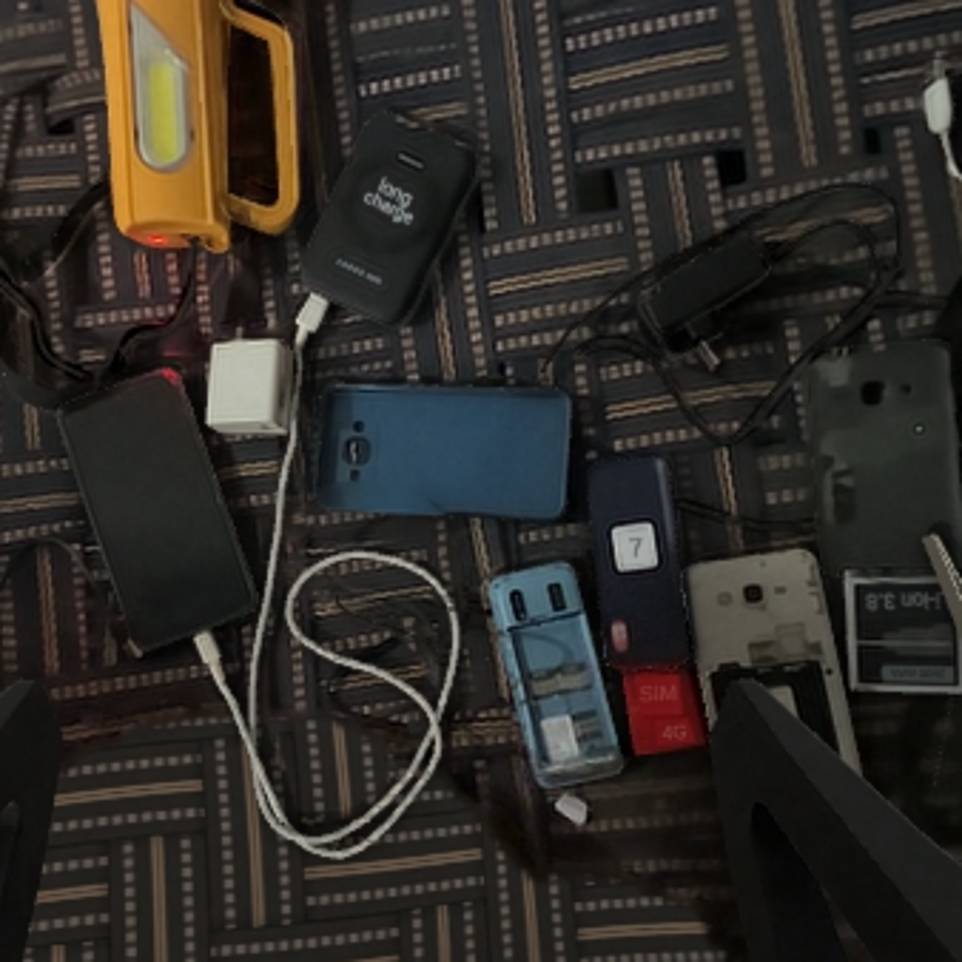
the black phone near (118, 448) depth from viewpoint: 52.7 centimeters.
the yellow torch depth from viewpoint: 48.9 centimeters.
the grey phone back cover near (895, 490) depth from viewpoint: 46.7 centimeters.
the blue phone case near (362, 456) depth from viewpoint: 51.9 centimeters.
the white looped cable near (260, 772) depth from viewpoint: 50.4 centimeters.
the black power bank depth from viewpoint: 51.7 centimeters.
distance from camera to the light blue open phone near (513, 607): 50.4 centimeters.
the light blue open phone near (513, 607) end-to-end length: 12.1 centimeters.
